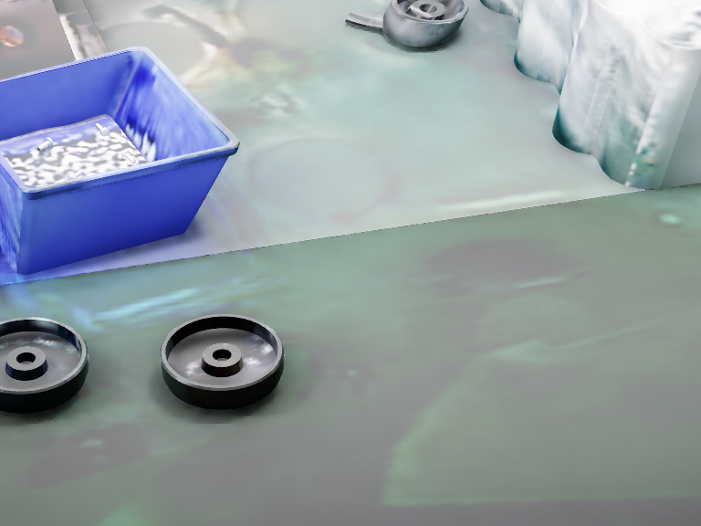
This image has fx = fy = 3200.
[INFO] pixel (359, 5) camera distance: 6.4 ft
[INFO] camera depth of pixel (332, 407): 5.4 ft
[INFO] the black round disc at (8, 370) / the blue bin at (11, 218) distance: 0.4 ft
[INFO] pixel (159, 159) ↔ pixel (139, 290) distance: 0.3 ft
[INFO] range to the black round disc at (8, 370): 5.4 ft
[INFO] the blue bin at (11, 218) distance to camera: 5.6 ft
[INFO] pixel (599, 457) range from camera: 5.3 ft
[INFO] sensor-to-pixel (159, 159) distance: 5.9 ft
